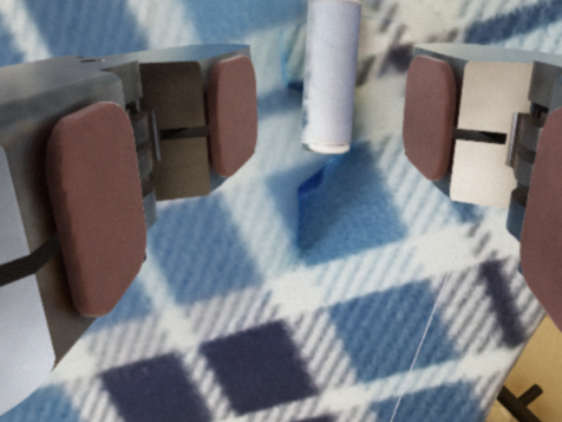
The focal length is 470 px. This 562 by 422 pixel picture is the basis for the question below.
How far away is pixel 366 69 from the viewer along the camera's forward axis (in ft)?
0.647

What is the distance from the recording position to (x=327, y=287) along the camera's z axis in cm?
22.8

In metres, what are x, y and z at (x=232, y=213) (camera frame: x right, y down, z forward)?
(-0.023, 0.001, 0.222)

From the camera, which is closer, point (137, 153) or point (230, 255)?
point (137, 153)

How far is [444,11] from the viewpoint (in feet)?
0.617

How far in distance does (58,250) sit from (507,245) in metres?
0.202

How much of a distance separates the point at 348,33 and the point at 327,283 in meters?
0.115

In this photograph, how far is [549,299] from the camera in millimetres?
68

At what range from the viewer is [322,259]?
22.4 cm

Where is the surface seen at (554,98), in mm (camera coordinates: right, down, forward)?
(42, -17, 70)

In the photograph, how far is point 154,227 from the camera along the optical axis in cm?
22.7

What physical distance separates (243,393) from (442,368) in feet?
0.333

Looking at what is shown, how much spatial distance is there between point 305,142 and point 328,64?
0.033m

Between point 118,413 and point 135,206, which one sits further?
point 118,413

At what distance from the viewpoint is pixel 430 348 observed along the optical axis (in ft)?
0.764

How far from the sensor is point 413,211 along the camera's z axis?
214 mm

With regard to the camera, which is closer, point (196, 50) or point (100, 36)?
point (196, 50)
